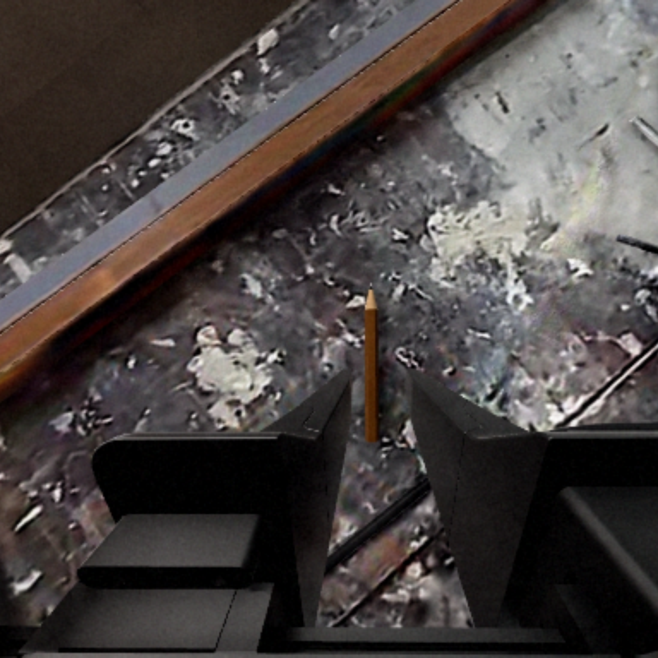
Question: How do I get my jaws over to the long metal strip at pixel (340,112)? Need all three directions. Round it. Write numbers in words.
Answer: two centimetres left, twelve centimetres up, six centimetres forward

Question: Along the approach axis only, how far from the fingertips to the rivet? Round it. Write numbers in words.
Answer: eight centimetres

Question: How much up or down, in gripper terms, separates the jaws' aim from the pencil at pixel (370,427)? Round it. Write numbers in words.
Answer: three centimetres down

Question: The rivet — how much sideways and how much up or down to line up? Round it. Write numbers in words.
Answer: sixteen centimetres right, twelve centimetres up

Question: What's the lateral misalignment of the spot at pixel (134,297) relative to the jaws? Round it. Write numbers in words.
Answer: thirteen centimetres left

